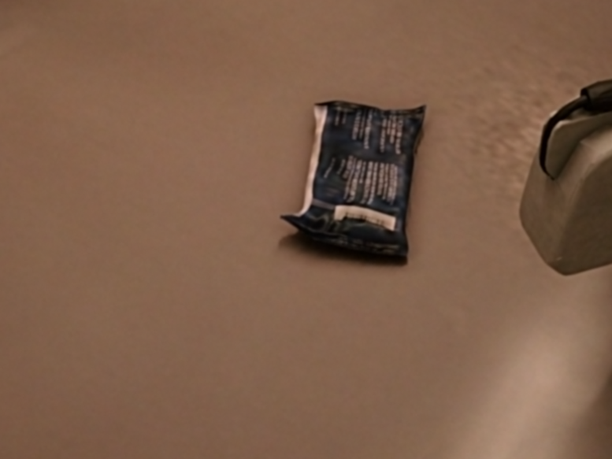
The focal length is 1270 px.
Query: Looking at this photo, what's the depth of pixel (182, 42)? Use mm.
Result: 769 mm
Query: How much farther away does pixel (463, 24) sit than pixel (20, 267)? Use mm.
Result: 126 mm
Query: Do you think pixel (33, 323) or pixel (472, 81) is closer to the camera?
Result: pixel (33, 323)
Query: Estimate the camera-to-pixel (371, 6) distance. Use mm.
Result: 791 mm
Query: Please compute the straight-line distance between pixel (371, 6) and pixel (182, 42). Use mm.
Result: 120 mm
